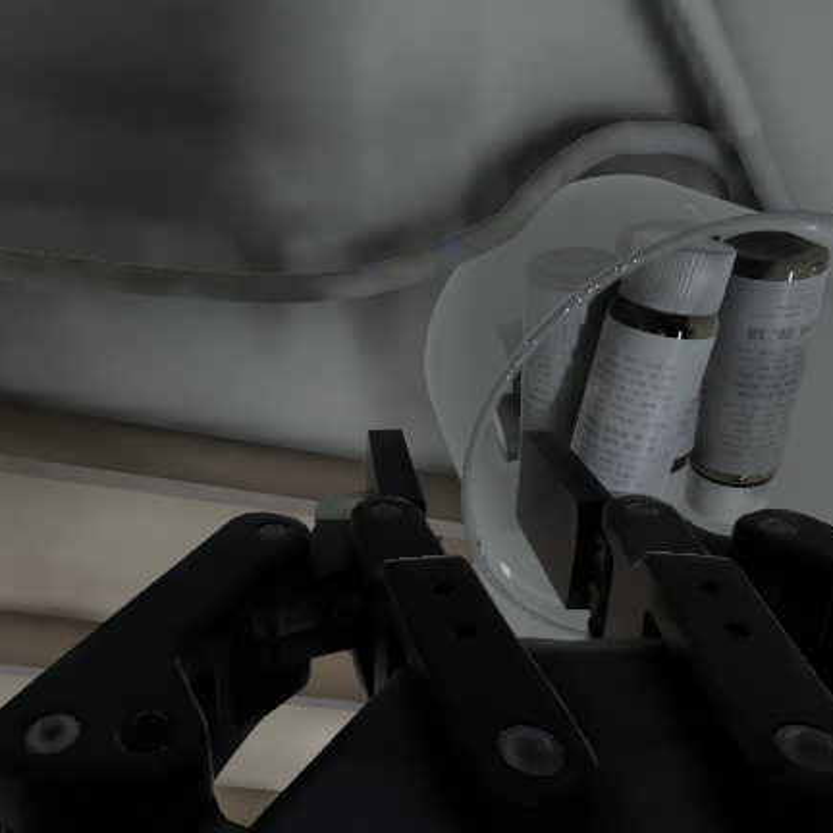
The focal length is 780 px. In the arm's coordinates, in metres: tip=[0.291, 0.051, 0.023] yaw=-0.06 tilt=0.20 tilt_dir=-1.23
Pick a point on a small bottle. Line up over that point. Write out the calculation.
Small bottle: at (637, 452)
Where the gripper would land: (395, 327)
Error right in the image ≈ 0.044 m
Error up in the image ≈ -0.002 m
Image right, in the arm's axes = (cos(yaw), sin(yaw)) = (cos(-0.06), sin(-0.06)) = (0.998, -0.060)
Image up, in the arm's axes = (-sin(yaw), cos(yaw)) = (0.060, 0.998)
Move = error right × image right + error up × image up = 0.044 × (0.998, -0.060) + (-0.002) × (0.060, 0.998) = (0.044, -0.005) m
Goal = tip + move = (0.291, 0.051) + (0.044, -0.005) = (0.335, 0.046) m
Distance to move = √(0.044² + (-0.005)²) = 0.044 m
Lined up before the move (within 0.02 m)? 0.044 ≥ 0.02, so no
